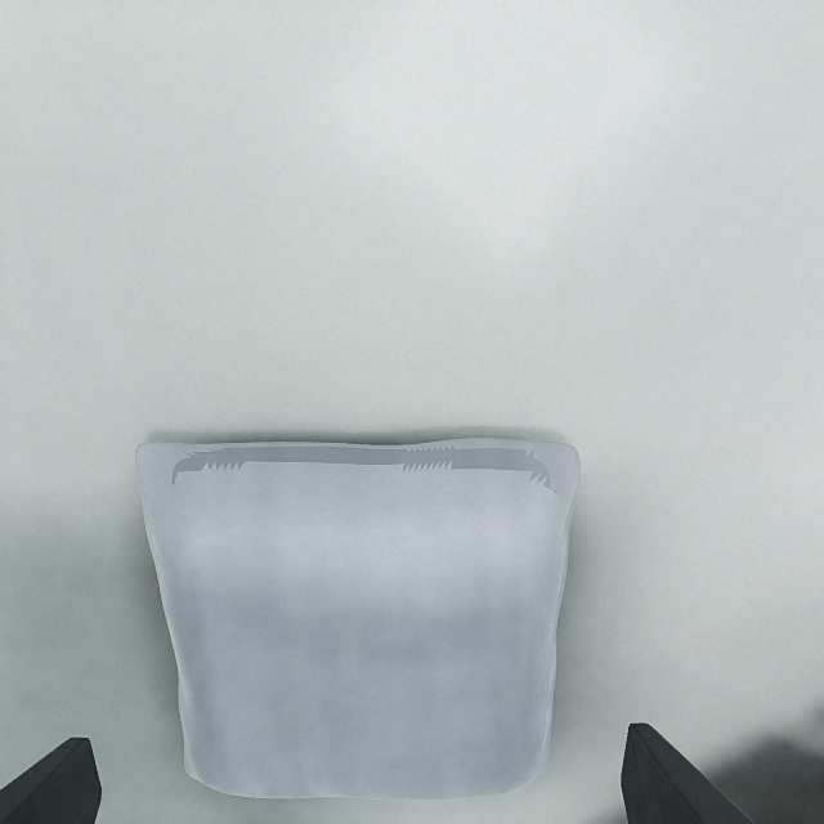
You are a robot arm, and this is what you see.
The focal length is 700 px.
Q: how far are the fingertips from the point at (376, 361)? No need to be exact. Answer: Approx. 7 centimetres.
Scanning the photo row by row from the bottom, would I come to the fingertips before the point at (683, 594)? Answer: Yes.
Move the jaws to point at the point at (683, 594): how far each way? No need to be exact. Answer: Right: 7 centimetres, then up: 0 centimetres.
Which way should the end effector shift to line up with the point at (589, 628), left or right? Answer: Right.
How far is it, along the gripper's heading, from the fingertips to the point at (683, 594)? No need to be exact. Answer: Approx. 4 centimetres.
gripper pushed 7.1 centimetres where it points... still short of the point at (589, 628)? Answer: No.
